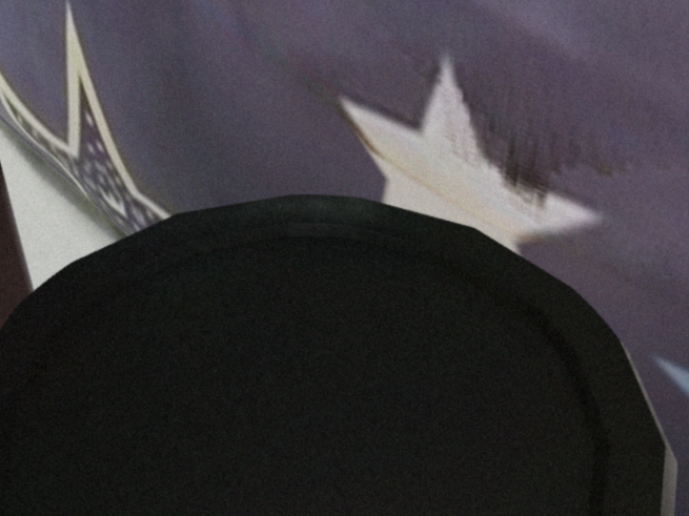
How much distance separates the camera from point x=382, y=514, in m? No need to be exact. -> Approx. 0.08 m
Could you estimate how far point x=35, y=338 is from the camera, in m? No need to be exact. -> Approx. 0.09 m
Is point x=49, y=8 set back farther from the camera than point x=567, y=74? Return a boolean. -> True
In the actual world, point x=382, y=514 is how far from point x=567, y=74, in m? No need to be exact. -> Approx. 0.14 m
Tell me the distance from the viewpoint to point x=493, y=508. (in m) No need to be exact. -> Approx. 0.08 m
